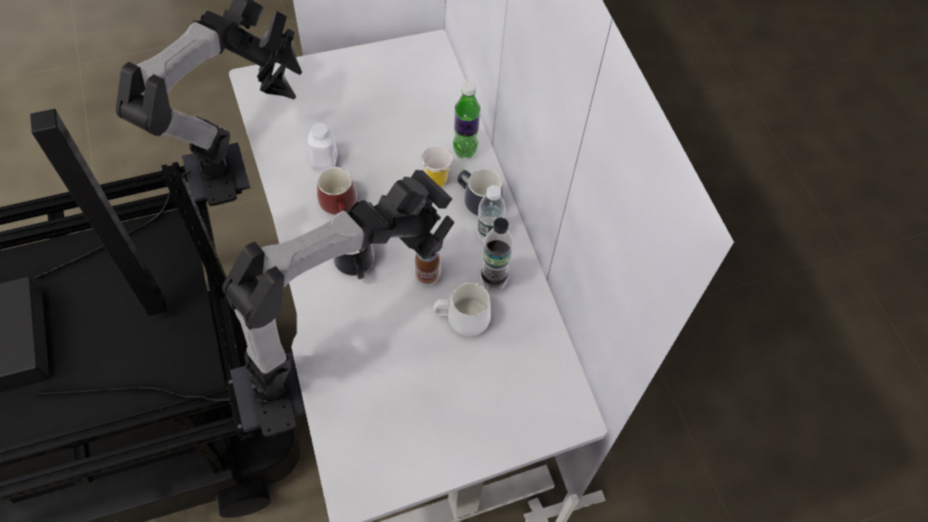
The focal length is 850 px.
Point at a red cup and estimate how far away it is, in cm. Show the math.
Position in the image: (331, 190)
Edges: (317, 196), (354, 184)
Span in pixels = sqrt((354 - 317)**2 + (196 - 184)**2) = 39 px
Actual span ~ 9.1 cm
Depth = focal length * actual span / span in pixels = 850 * 9.1 / 39 = 198.3 cm
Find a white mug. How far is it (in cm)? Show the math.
Position in the image: (474, 320)
Edges: (451, 326), (483, 287)
Span in pixels = sqrt((483 - 451)**2 + (326 - 287)**2) = 50 px
Actual span ~ 11.3 cm
Depth = focal length * actual span / span in pixels = 850 * 11.3 / 50 = 192.1 cm
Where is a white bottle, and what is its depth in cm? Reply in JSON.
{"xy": [317, 140], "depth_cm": 198.1}
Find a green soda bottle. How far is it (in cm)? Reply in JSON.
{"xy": [468, 116], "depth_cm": 195.7}
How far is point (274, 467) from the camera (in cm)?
227.5
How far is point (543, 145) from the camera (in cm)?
172.3
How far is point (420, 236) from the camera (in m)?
1.699
